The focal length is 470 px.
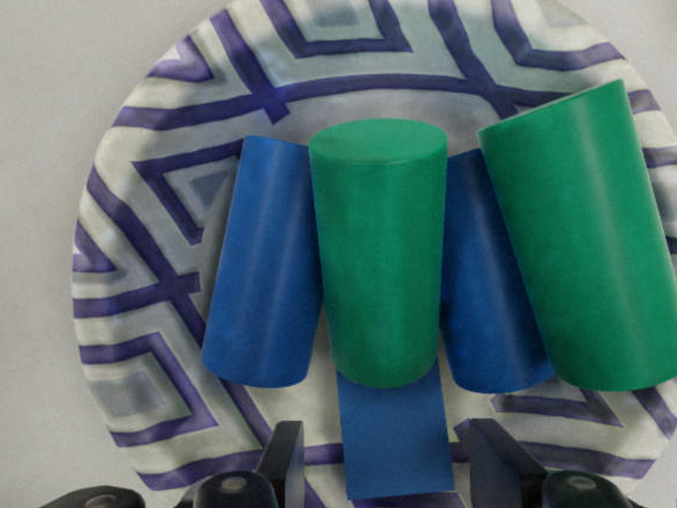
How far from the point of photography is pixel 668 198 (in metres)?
0.104

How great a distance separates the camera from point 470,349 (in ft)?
0.390

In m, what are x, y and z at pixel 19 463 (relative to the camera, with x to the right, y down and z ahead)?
(-0.103, 0.068, 0.155)

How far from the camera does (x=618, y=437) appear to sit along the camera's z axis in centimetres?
11.3

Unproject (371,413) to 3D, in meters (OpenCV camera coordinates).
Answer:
(0.009, 0.044, 0.130)

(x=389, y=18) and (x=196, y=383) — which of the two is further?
(x=196, y=383)

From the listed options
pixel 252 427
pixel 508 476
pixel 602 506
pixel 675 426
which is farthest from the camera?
pixel 252 427

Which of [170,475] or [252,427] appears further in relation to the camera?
[252,427]

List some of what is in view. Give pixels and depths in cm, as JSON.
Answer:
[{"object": "green cylinder", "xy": [386, 185], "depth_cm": 9.0}]

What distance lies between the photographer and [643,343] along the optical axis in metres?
0.093

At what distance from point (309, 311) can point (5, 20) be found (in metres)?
0.122

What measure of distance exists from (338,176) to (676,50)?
117mm

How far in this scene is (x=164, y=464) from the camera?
11.3cm

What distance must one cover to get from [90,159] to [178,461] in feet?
0.295

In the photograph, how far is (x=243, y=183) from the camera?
0.115 m

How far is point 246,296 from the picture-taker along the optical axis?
0.373ft

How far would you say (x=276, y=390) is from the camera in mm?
144
